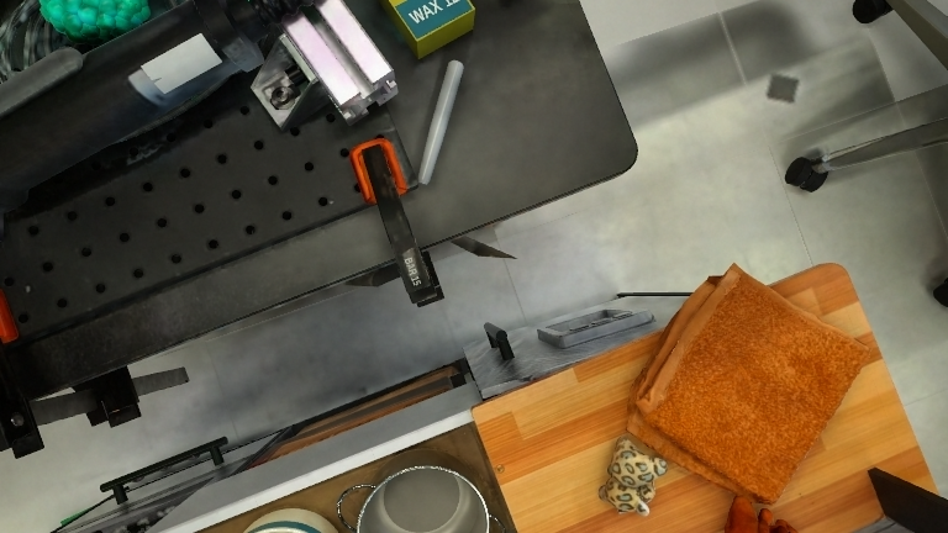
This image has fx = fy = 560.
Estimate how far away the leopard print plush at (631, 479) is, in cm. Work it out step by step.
Real span ≈ 6.0 cm
Endpoints: (618, 510), (643, 452)
Span in pixels = √((643 − 618)² + (510 − 452)²) = 63 px
Depth = focal length × real span ÷ span in pixels = 560 × 6.0 ÷ 63 = 53.3 cm
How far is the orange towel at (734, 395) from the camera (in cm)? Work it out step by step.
Real span ≈ 18.7 cm
Endpoints: (688, 471), (792, 303)
Span in pixels = √((792 − 688)² + (471 − 303)²) = 198 px
Depth = focal length × real span ÷ span in pixels = 560 × 18.7 ÷ 198 = 52.9 cm
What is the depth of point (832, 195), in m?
1.17
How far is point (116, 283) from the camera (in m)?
0.36
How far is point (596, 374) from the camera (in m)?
0.54
